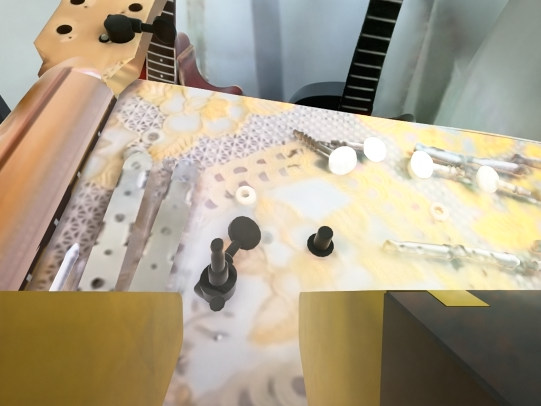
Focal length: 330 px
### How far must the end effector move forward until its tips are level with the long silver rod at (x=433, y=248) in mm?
82 mm

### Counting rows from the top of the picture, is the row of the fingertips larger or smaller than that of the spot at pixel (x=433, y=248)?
larger

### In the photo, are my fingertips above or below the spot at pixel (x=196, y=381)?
above

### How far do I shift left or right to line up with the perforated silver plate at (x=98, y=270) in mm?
left 68 mm

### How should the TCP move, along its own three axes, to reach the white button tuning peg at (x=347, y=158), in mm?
right 54 mm, up 45 mm and forward 116 mm

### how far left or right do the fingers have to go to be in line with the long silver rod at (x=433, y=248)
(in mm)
right 92 mm

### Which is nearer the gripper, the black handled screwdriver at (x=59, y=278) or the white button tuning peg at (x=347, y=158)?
the black handled screwdriver

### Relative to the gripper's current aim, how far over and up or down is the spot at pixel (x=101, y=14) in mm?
left 114 mm and up 150 mm

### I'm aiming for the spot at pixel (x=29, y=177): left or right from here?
left

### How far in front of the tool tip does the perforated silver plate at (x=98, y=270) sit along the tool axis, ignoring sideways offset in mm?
56 mm

